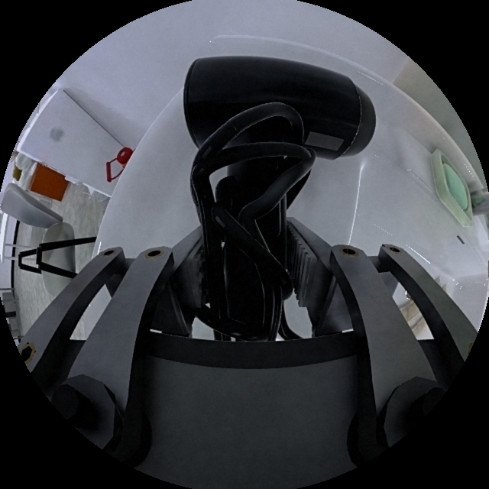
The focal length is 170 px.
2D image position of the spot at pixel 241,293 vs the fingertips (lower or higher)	lower
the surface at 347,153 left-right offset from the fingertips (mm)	right 67
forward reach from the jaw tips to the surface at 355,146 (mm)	5
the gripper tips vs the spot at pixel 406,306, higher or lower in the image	higher
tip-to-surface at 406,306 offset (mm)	right 334, down 172 and forward 75
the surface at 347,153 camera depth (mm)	94
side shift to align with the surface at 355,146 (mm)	right 69
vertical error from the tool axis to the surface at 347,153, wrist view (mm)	up 59
